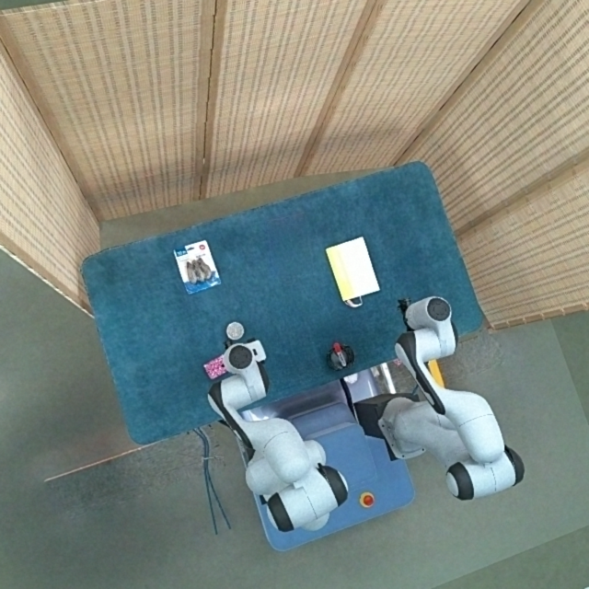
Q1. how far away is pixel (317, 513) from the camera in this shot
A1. approximately 1.71m

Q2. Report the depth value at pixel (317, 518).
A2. approximately 1.73m

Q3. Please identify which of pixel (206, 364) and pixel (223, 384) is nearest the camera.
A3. pixel (223, 384)

